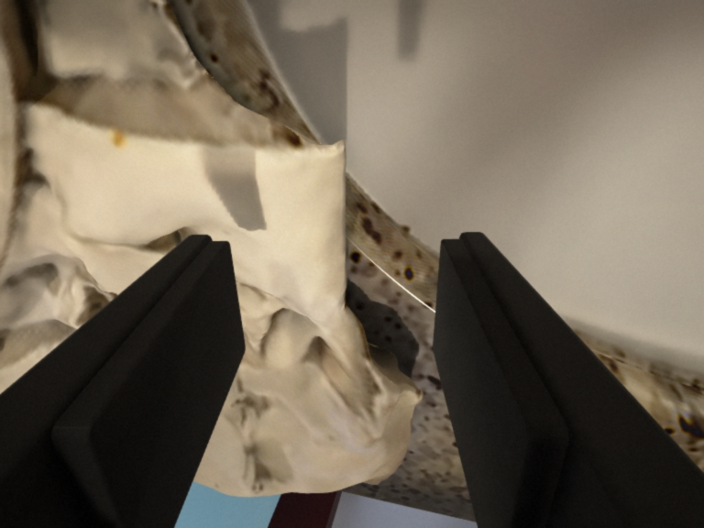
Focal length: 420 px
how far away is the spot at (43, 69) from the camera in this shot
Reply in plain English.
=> The camera is separated from the spot at (43, 69) by 117 mm.
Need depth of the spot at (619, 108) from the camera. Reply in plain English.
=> The picture puts the spot at (619, 108) at a depth of 191 mm.
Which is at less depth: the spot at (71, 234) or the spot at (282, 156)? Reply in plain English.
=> Comparing the spot at (71, 234) with the spot at (282, 156), the nearer to the camera is the spot at (282, 156).
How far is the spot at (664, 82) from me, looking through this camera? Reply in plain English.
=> From where the picture was taken, the spot at (664, 82) is about 192 mm away.
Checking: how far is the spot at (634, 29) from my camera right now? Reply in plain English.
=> Judging by eye, the spot at (634, 29) is 190 mm from the camera.
